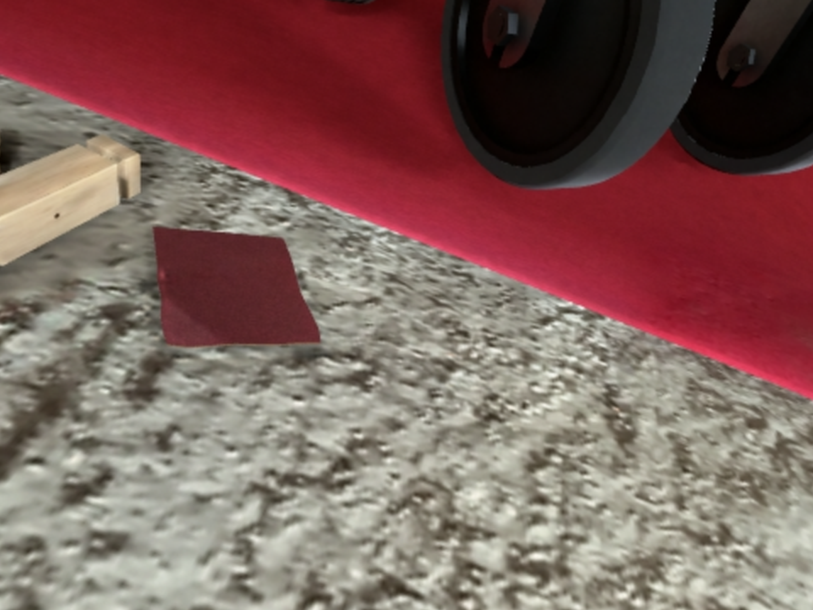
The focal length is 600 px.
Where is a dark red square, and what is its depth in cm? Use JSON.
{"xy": [249, 285], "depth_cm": 29.8}
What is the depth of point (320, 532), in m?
0.22
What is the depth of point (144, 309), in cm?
27.0
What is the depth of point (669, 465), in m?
0.29
